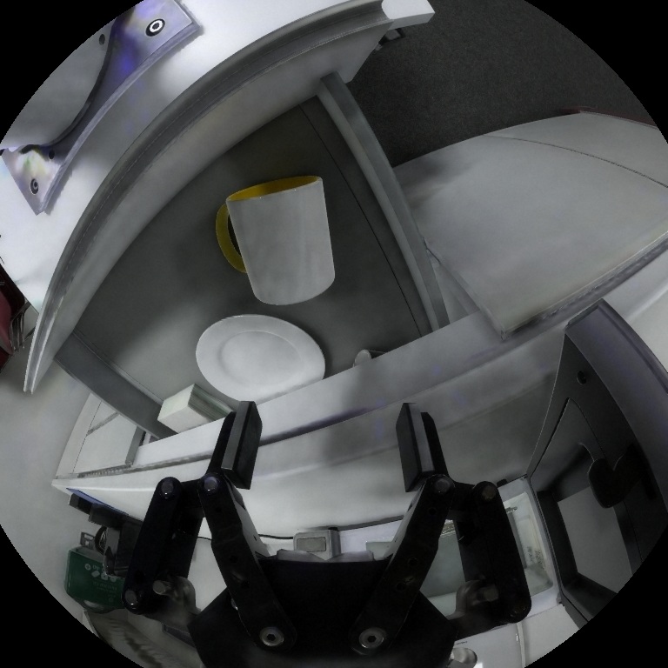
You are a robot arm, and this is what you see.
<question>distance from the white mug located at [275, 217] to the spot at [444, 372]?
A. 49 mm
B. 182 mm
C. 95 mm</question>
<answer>B</answer>
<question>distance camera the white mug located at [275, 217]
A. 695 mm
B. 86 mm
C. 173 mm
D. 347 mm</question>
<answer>C</answer>
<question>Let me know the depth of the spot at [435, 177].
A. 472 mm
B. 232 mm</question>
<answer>A</answer>
